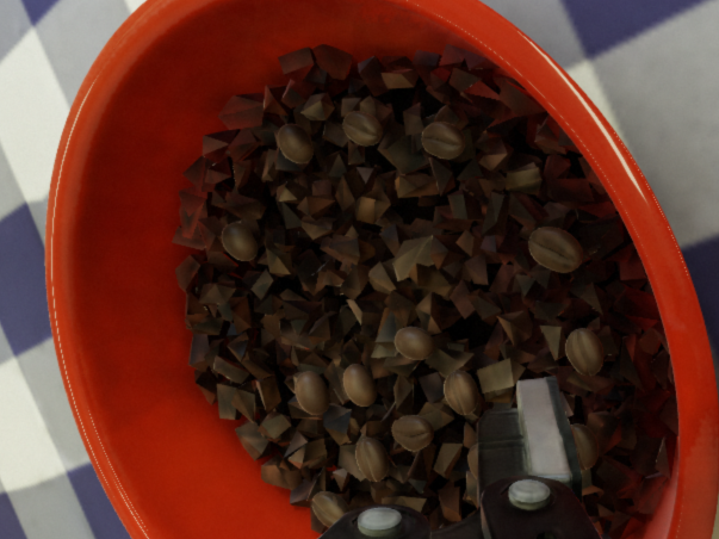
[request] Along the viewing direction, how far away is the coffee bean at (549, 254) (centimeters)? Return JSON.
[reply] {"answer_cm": 18.7}
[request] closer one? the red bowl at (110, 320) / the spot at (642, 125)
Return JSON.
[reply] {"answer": "spot at (642, 125)"}
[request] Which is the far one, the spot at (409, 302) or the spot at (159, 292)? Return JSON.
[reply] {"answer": "spot at (159, 292)"}
